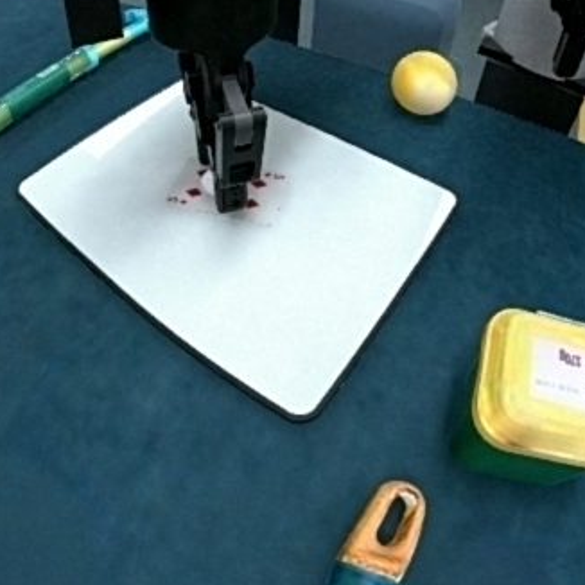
So which is further, the yellow ball at (x=429, y=92) or the tub at (x=558, y=411)?
Answer:
the yellow ball
Of the two, the white board at (x=325, y=277) and the surface at (x=223, y=20), which is closest to the camera?
Answer:
The surface at (x=223, y=20) is nearer the lens.
For the surface at (x=148, y=131) and the surface at (x=158, y=244), whose distance to the camera is larger?
Answer:
The surface at (x=148, y=131), it's more distant.
the depth at the surface at (x=291, y=144)?
Answer:
38.1 centimetres or so.
does the surface at (x=139, y=227) sit further than 20 centimetres away from the lens
(yes/no)
Answer:
yes
Relative to the camera, is the surface at (x=140, y=291) farther off than the surface at (x=323, y=198)? (yes/no)
Answer:
no
Measure how far the tub at (x=558, y=411) and the yellow ball at (x=429, y=92) are from each other.
Answer:
Roughly 30.9 centimetres in a straight line.
Work out how far the white board at (x=325, y=277) is from the surface at (x=223, y=20).
Answer:
Roughly 16.9 centimetres in a straight line.
